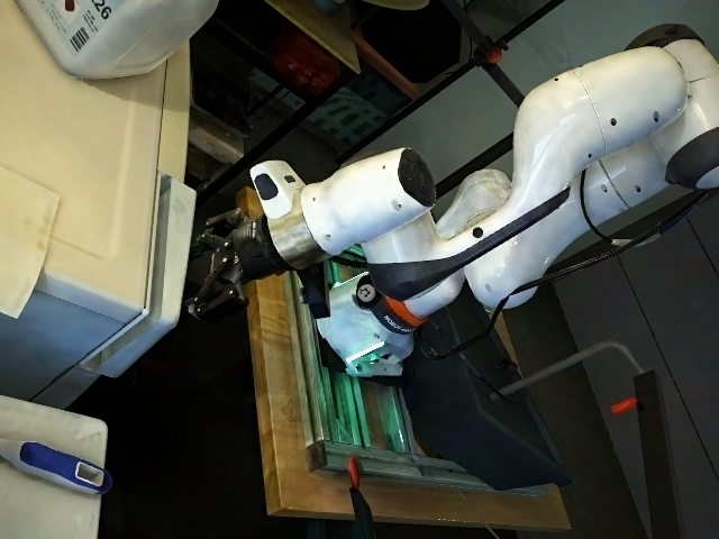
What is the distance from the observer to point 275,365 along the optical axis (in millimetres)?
1134

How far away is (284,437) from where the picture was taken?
107.0cm

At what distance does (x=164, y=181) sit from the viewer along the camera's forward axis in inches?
35.21

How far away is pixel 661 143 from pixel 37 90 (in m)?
0.74

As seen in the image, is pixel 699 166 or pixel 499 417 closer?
pixel 699 166

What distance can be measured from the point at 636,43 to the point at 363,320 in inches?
22.87

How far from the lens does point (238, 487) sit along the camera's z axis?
80.81 inches

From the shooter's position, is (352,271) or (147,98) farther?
(352,271)

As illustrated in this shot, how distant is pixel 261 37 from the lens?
1.74 m

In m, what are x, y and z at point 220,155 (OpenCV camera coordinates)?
(-0.413, -0.340, 2.042)

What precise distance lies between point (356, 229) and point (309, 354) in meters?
0.46

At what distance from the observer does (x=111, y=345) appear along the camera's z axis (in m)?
0.84

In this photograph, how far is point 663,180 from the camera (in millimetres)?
919

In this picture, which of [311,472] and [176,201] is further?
[311,472]

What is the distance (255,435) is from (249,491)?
0.19 meters

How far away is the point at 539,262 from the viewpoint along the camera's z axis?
0.98m

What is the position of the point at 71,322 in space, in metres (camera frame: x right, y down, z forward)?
(-0.314, 0.058, 0.748)
